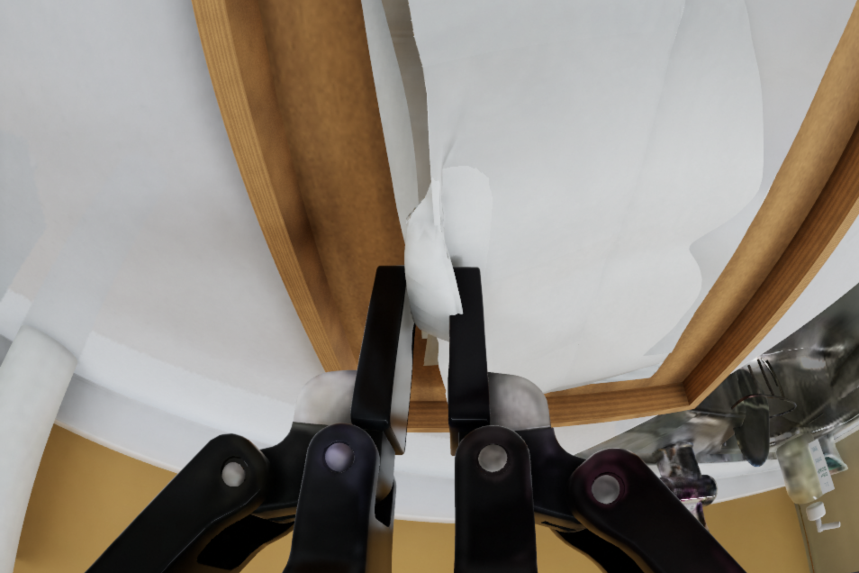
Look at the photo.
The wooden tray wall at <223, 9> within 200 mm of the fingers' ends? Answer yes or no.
Yes.
